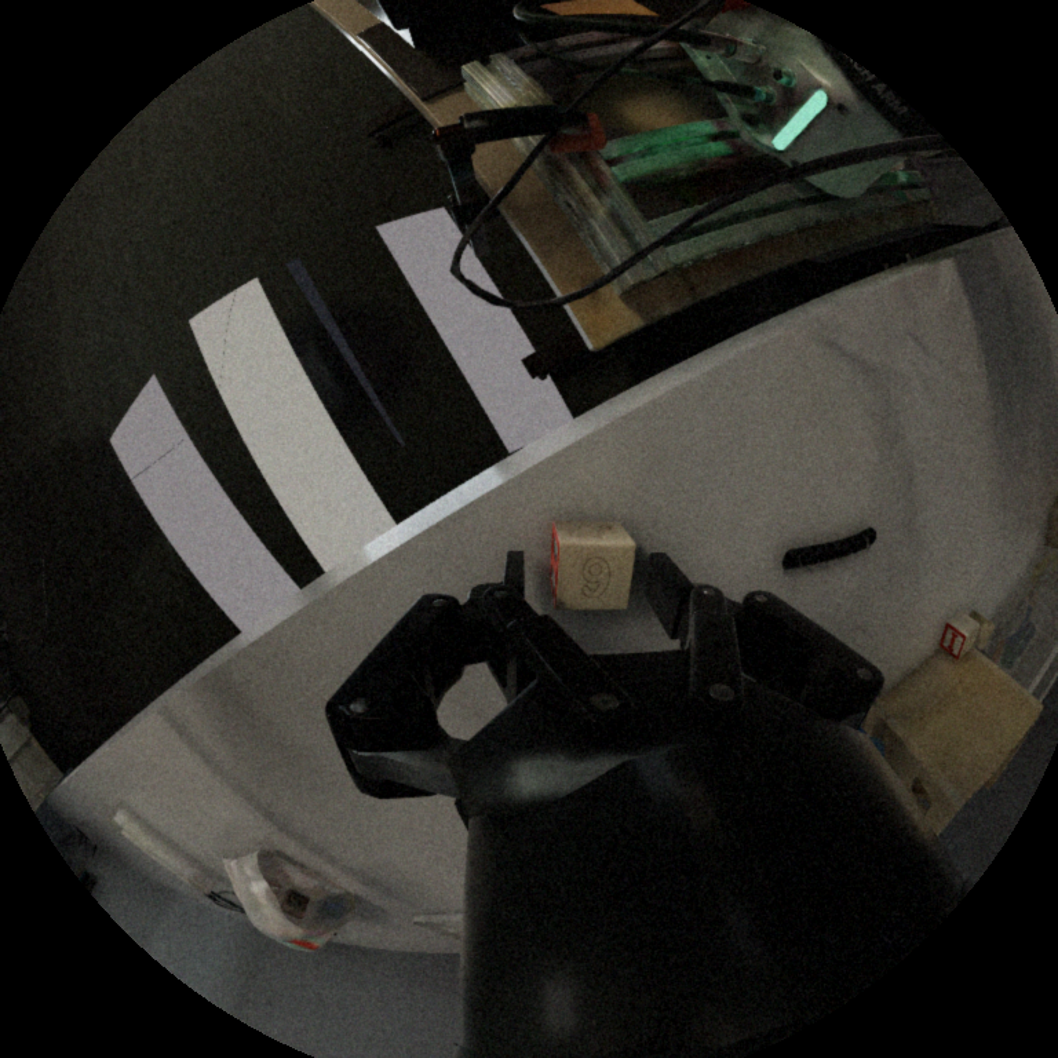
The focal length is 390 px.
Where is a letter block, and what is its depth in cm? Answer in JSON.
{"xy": [583, 553], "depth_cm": 14.8}
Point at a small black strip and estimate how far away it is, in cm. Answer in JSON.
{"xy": [856, 544], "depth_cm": 17.3}
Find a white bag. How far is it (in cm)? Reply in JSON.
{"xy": [299, 896], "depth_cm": 28.8}
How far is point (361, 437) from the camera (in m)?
1.182
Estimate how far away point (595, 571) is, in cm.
15.1
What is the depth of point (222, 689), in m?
0.211
